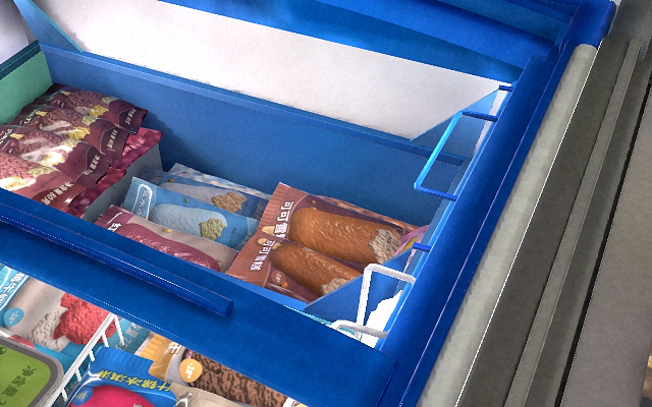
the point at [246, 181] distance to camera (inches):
40.5
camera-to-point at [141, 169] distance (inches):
39.7
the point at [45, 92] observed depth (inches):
41.7
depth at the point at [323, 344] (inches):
19.0
